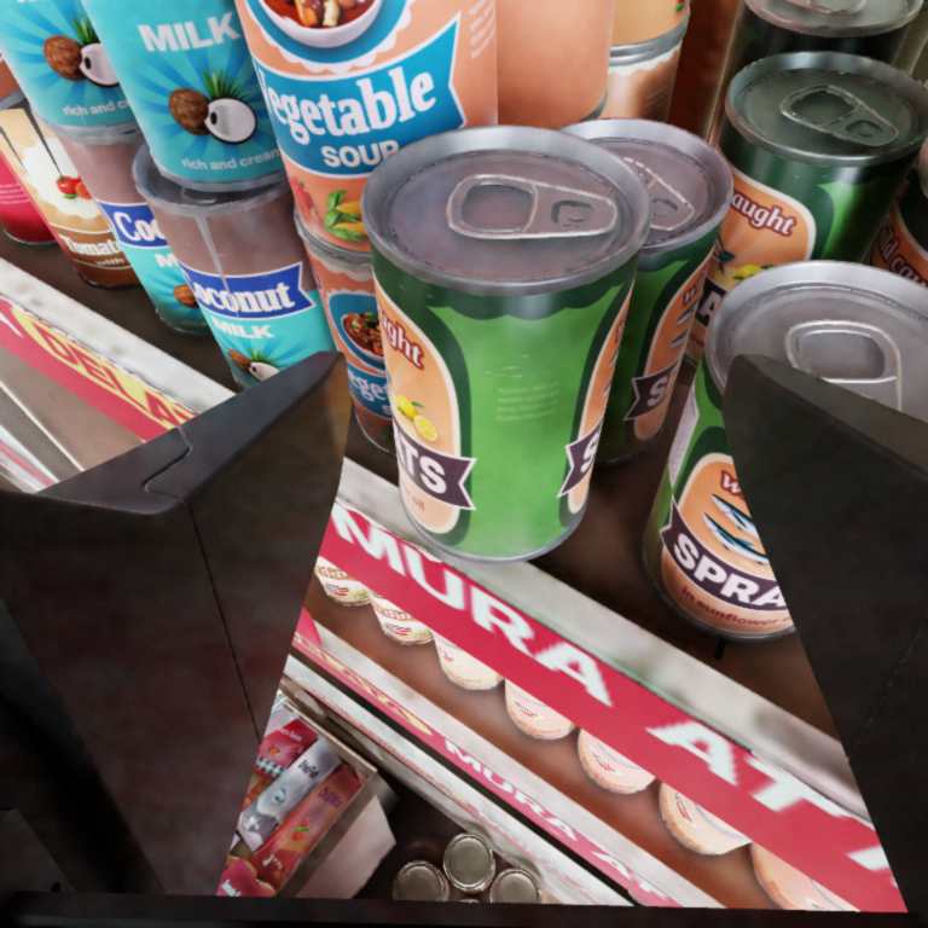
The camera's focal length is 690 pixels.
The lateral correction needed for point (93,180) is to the left.
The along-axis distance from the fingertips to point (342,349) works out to 8.8 cm.
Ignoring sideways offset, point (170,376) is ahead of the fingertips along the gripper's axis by 10.1 cm.
